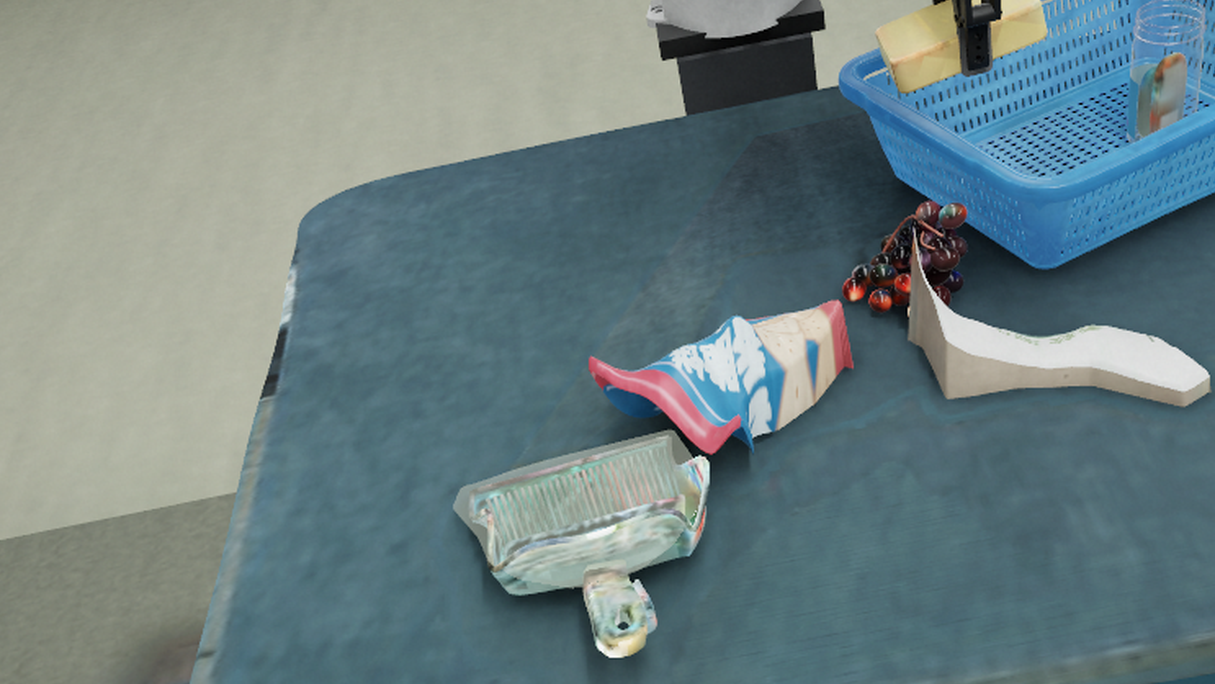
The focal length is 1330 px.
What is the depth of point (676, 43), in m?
1.355
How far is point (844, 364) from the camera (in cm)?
94.1
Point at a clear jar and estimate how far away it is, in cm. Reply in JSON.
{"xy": [1173, 94], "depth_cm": 103.2}
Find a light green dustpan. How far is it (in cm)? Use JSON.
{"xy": [641, 519], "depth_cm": 78.7}
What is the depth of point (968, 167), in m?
0.932
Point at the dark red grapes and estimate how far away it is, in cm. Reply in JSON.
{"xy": [932, 251], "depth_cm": 93.9}
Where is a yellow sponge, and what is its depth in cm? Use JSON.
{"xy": [913, 61], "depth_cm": 92.7}
